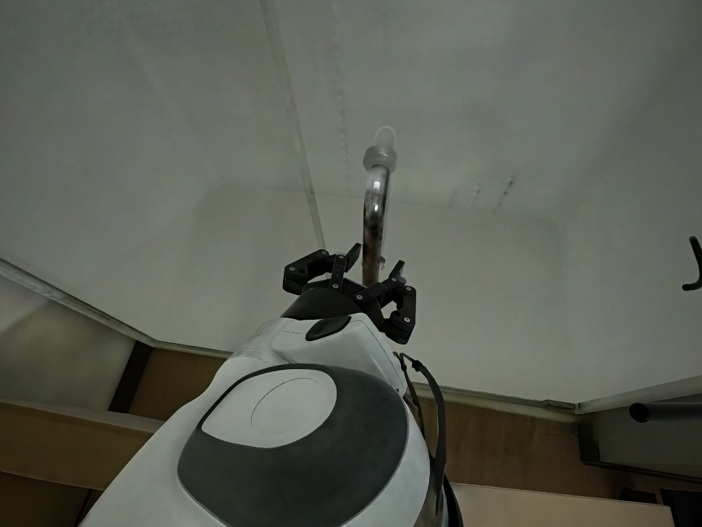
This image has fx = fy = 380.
Q: Between the spot at pixel (x=539, y=443) and the spot at pixel (x=64, y=498), which is at greater depth?
A: spot at pixel (x=539, y=443)
Q: what's the real distance the spot at pixel (x=539, y=443) to the spot at pixel (x=64, y=498)
[cm] Roughly is fine.
A: 133
Q: depth from camera for the spot at pixel (x=557, y=425)
[cm] Roughly is fine.
A: 130
Q: Tell me the distance from the viewpoint to the spot at pixel (x=393, y=392). [cm] Roughly is fine.
A: 18
